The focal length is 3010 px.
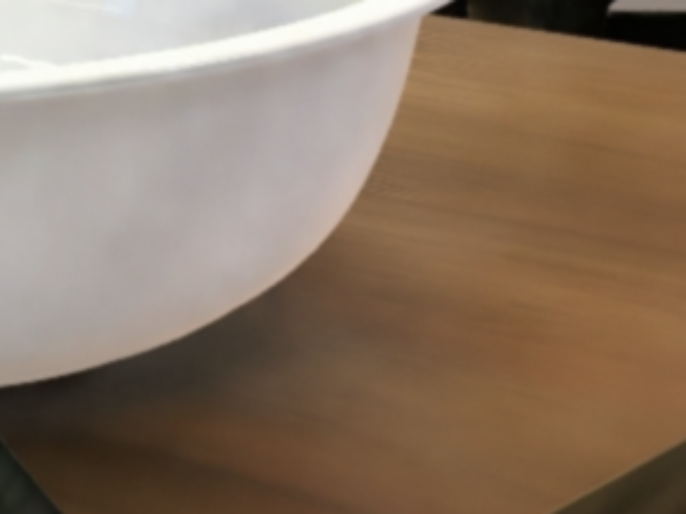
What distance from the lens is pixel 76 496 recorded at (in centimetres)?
49.3

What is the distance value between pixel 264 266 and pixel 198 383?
2.6cm

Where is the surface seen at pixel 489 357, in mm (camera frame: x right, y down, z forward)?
(27, 18, 551)

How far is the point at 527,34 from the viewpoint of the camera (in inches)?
30.95

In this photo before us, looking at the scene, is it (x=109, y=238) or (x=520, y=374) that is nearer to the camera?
(x=109, y=238)

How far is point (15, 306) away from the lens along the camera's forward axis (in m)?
0.502

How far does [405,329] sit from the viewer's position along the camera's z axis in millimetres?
567

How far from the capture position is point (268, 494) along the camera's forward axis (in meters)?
0.491

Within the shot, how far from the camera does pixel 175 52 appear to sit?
0.481 meters

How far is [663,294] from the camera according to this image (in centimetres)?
58.2

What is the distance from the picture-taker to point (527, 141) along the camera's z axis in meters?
0.688

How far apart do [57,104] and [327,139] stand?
0.199 ft

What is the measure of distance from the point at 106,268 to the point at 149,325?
22mm

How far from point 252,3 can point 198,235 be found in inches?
5.14

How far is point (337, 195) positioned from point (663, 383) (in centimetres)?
6.7

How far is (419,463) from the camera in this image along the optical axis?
502 millimetres

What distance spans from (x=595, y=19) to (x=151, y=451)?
0.388 m

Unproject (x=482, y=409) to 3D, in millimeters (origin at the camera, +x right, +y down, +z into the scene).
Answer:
(24, 27, 526)

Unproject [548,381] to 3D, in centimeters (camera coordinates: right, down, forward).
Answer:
(3.6, 2.2, 53.8)
